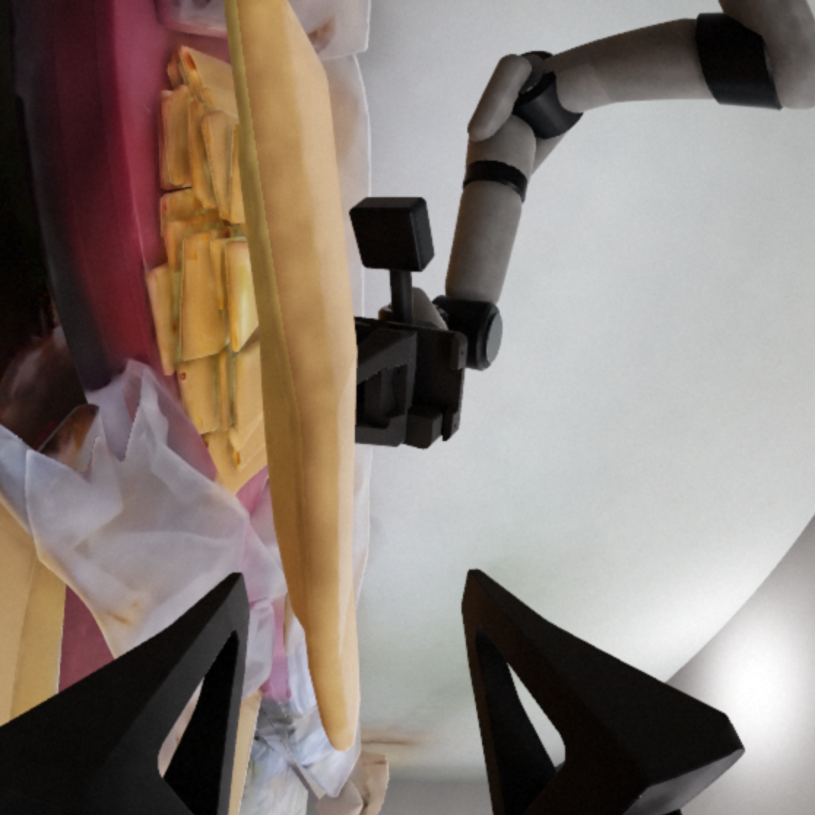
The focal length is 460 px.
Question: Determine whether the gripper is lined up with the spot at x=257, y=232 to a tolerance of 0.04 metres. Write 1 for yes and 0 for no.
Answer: 0

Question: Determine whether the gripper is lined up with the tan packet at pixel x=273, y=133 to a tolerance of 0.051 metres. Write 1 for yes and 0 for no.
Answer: 0

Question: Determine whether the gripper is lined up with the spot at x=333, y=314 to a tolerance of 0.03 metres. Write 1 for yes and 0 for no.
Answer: 0

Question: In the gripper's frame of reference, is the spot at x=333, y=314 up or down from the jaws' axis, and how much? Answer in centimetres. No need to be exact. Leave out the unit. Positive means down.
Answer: -6

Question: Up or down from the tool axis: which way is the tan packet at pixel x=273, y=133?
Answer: up

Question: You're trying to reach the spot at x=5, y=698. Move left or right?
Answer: left

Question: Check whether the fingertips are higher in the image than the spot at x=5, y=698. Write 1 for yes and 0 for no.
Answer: 1

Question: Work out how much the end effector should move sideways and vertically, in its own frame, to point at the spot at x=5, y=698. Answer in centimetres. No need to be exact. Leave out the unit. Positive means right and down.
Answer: [-32, 24]

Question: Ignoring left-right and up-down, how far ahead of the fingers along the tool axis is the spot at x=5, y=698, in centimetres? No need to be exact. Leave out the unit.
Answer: 8

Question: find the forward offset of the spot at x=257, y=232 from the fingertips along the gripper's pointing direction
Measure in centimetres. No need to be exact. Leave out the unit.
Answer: 1

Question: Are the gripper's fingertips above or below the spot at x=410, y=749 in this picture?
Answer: above

